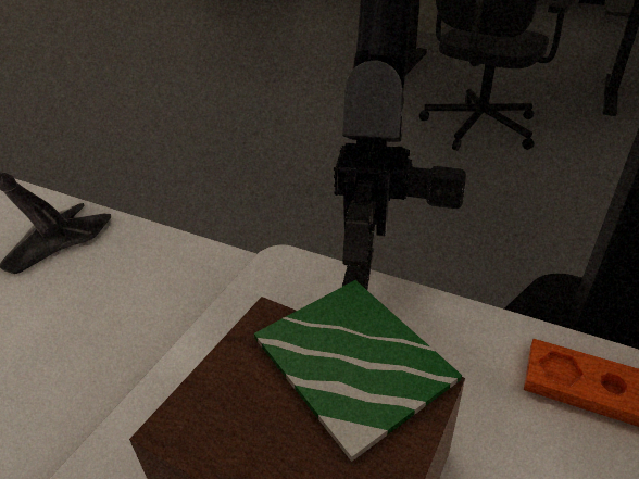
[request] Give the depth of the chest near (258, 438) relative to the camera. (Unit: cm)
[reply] 41.3
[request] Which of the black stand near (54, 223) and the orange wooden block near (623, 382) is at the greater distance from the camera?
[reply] black stand
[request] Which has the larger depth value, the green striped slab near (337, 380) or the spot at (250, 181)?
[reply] spot at (250, 181)
